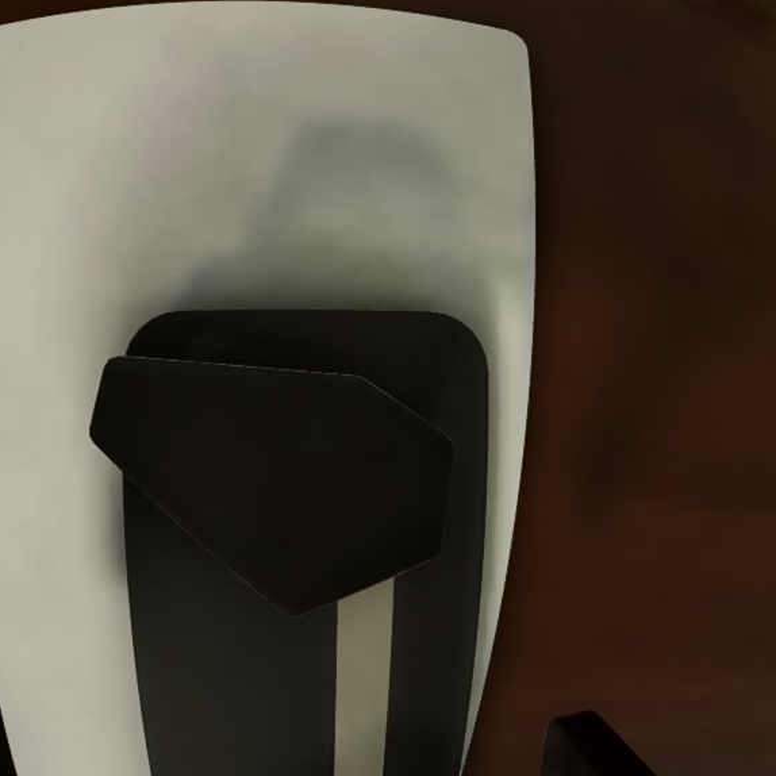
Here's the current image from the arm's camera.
Taken left-right from the claw, point (250,765) is located 0.004 meters left.
Projected onto the approach axis, the distance from the fingertips to point (408,710) comes to 0.005 meters.
The forward distance from the fingertips along the approach axis to point (473,607) is 0.005 meters.
From the hand's current position, point (408,710) is to the right.
For the fingers to line up with point (473,607), the hand should shift 0.035 meters right.
